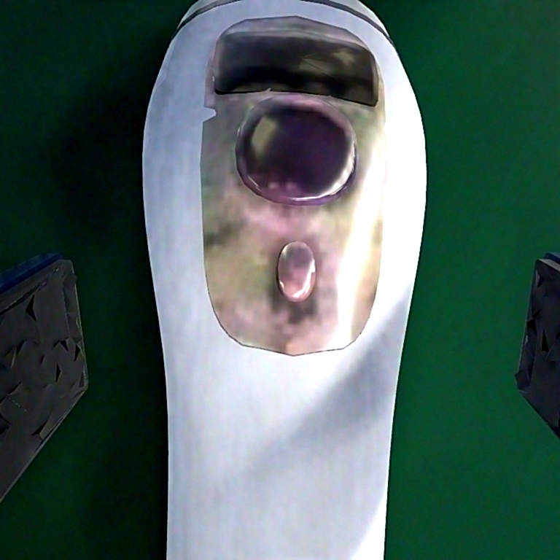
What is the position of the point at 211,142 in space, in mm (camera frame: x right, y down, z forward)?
(-14, -28, 102)

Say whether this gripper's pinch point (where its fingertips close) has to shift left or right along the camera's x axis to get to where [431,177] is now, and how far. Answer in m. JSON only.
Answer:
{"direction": "right", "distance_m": 0.050}

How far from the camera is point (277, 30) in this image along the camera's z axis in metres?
0.11

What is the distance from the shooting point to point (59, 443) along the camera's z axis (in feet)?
0.41

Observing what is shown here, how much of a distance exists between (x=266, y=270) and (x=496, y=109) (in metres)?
0.15

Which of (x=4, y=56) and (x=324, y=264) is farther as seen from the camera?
(x=4, y=56)

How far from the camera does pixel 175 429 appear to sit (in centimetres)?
9.8

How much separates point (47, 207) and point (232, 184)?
72 millimetres

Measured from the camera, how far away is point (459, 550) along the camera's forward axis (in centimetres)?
14.0

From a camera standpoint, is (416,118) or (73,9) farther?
(73,9)

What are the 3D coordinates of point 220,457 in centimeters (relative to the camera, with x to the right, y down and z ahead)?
(-1.1, 3.3, 9.2)

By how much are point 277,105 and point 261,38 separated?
2.0 cm

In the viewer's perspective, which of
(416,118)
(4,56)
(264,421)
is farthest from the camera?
(4,56)

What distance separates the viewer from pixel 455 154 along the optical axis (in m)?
0.18

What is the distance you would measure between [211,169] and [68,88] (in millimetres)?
85

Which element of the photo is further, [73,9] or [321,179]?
[73,9]

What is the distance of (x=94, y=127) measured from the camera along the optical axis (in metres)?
0.15

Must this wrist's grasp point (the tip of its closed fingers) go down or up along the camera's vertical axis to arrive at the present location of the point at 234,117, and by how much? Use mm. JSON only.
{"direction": "up", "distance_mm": 42}

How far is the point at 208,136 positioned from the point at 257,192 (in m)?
0.02

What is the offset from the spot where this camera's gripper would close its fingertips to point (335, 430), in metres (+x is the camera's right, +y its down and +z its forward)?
(0.007, 0.020, 0.002)

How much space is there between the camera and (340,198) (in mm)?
100

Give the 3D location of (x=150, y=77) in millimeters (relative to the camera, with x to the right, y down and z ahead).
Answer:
(-42, -66, 163)

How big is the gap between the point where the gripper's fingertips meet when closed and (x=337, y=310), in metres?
0.009

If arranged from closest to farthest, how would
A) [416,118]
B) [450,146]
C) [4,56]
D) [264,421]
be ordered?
[264,421], [416,118], [4,56], [450,146]

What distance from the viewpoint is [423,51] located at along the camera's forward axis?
19.6 centimetres

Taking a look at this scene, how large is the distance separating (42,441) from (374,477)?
0.06m

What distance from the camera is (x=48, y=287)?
7.8 cm
